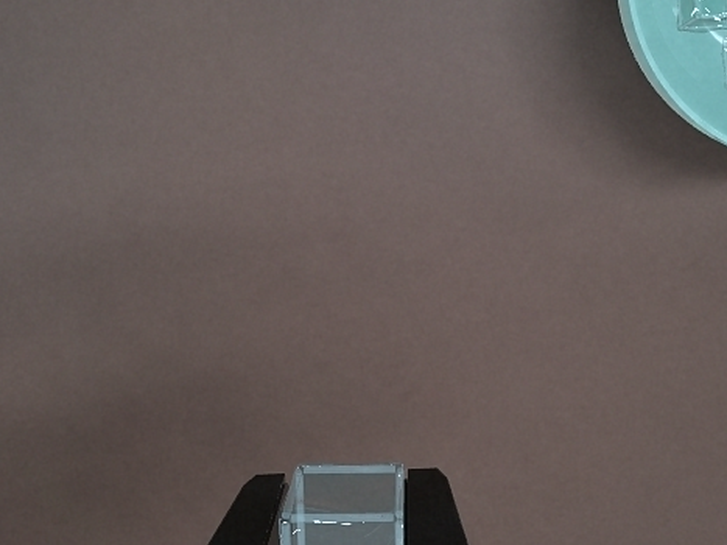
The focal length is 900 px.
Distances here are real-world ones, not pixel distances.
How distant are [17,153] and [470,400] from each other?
0.686ft

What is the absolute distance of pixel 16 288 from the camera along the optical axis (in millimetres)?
377

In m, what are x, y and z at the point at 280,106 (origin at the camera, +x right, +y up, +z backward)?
(-0.033, 0.066, -0.357)

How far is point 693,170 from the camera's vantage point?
1.170 feet

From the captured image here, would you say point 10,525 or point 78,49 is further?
point 10,525

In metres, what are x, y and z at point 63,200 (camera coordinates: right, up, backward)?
(-0.120, 0.029, -0.369)

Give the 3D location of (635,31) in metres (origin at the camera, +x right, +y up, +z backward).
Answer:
(0.089, 0.078, -0.287)

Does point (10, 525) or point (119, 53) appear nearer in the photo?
point (119, 53)

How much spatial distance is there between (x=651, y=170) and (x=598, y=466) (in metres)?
0.128

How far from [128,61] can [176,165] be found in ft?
0.145

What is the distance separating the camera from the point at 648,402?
0.378 m

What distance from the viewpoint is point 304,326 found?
0.376m

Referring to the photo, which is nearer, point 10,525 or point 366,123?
point 366,123

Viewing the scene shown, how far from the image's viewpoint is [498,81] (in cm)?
35.2

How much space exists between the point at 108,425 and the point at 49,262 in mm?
73

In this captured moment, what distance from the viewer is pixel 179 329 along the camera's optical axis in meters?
0.379

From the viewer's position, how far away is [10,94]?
36.0 cm

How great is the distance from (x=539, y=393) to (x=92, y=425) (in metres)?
0.188

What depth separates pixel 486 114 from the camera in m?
0.355

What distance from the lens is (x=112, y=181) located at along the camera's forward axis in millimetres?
366

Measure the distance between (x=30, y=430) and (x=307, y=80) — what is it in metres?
0.187
